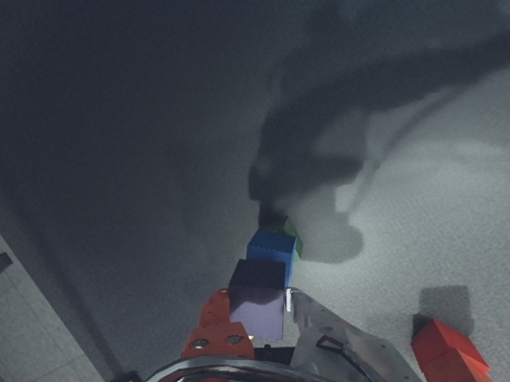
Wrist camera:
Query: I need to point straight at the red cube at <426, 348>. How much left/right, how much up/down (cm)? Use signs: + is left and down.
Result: (-12.6, 6.3)
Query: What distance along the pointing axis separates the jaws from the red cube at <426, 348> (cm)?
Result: 4.3
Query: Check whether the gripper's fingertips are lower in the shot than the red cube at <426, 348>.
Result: no
